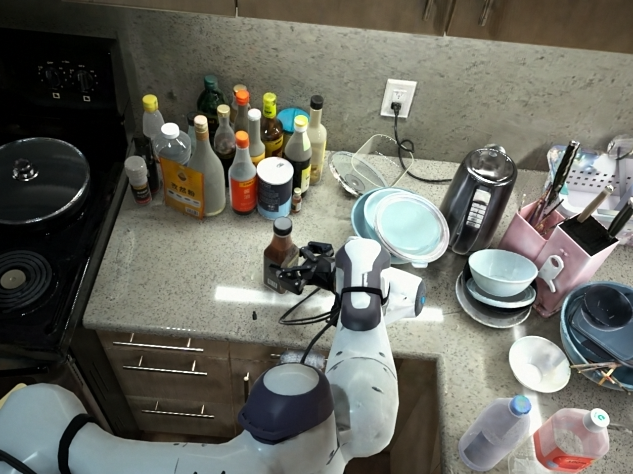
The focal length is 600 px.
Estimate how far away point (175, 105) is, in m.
1.576
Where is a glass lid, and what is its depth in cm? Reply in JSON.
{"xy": [45, 189], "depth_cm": 133.0}
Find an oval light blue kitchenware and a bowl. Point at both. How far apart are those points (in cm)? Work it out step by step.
Oval light blue kitchenware: pixel (406, 228), depth ≈ 138.6 cm
Bowl: pixel (502, 281), depth ≈ 128.2 cm
Difference in the image plane ≈ 22.2 cm
Depth difference = 138.6 − 128.2 = 10.4 cm
Distance = √(difference in the image plane² + depth difference²) = √(22.2² + 10.4²) = 24.5 cm
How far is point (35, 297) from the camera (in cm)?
125.5
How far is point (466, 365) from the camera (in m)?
1.313
